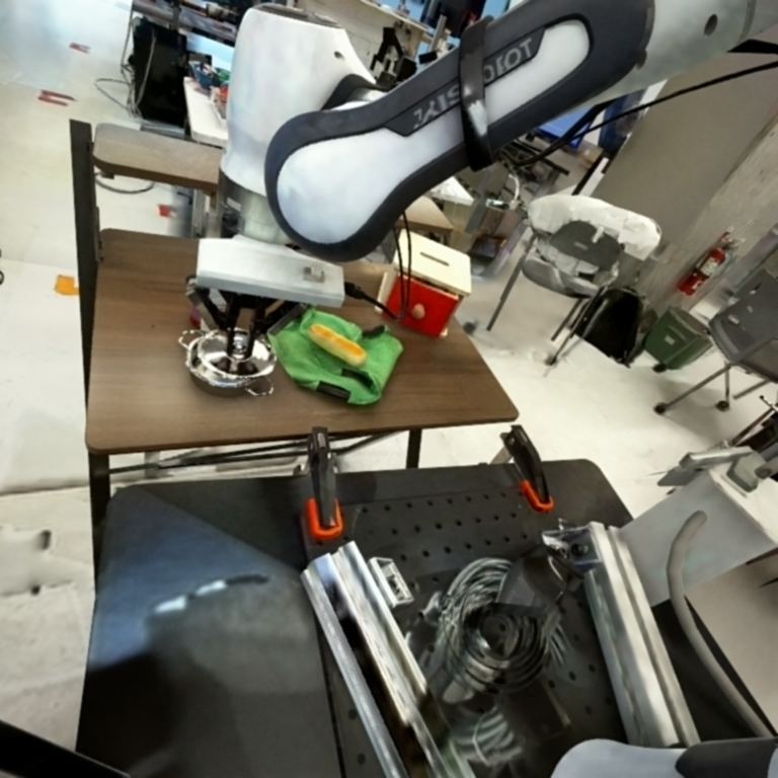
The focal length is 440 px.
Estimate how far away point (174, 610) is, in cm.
32.9
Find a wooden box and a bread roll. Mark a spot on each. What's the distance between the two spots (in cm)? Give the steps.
Wooden box: at (428, 261), depth ≈ 79.6 cm
Bread roll: at (324, 333), depth ≈ 67.0 cm
Offset across the image ≈ 22.4 cm
Depth offset = 79.6 - 67.0 = 12.6 cm
Distance = √(offset across the image² + depth offset²) = √(22.4² + 12.6²) = 25.7 cm
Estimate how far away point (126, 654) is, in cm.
30.1
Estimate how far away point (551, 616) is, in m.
0.43
